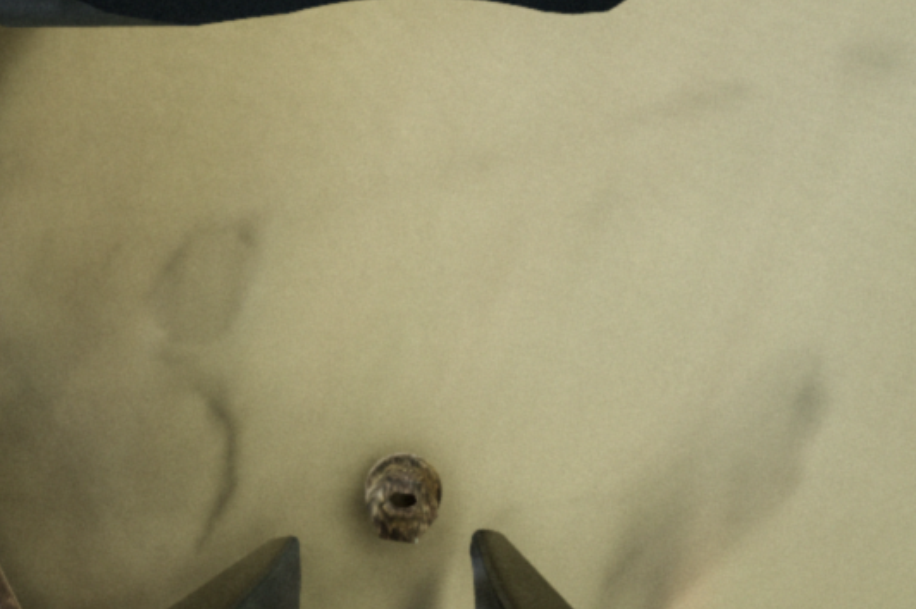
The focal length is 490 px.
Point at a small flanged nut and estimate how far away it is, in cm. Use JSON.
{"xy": [402, 465], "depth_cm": 9.5}
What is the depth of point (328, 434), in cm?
9.8
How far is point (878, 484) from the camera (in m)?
0.10
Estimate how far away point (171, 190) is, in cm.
9.6
